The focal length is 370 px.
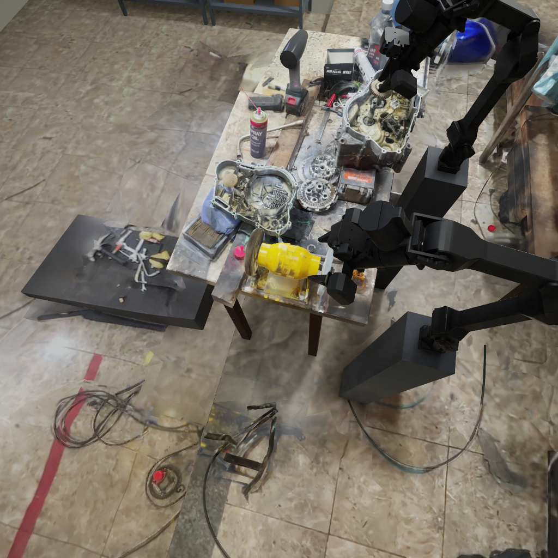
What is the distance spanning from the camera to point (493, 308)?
29.33 inches

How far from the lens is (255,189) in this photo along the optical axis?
1098mm

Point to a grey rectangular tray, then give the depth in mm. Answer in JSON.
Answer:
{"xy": [194, 234], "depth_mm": 1053}

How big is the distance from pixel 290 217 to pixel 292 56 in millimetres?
473

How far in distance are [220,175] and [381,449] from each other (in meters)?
1.406

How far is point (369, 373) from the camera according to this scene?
50.71 inches

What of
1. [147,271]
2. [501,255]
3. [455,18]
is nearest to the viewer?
[501,255]

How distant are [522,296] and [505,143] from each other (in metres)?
2.160

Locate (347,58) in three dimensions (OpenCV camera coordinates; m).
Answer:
(0.257, -0.823, 1.374)

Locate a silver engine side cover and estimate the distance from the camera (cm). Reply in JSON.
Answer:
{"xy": [246, 188], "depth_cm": 107.0}

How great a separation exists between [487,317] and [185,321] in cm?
173.9

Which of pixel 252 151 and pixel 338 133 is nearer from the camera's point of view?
pixel 338 133

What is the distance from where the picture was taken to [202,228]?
106.1 cm

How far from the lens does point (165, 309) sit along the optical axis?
85.03 inches

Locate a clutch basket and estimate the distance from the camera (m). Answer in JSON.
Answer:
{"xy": [316, 199], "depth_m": 1.117}

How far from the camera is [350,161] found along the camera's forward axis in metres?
1.100

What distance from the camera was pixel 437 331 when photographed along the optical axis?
845 millimetres

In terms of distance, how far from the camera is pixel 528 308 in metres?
0.667

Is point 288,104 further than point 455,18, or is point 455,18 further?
point 288,104

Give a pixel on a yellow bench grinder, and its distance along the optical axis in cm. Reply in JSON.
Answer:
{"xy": [286, 278], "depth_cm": 97.4}

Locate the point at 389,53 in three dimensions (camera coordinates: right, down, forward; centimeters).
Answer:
(24.3, -49.7, 81.2)
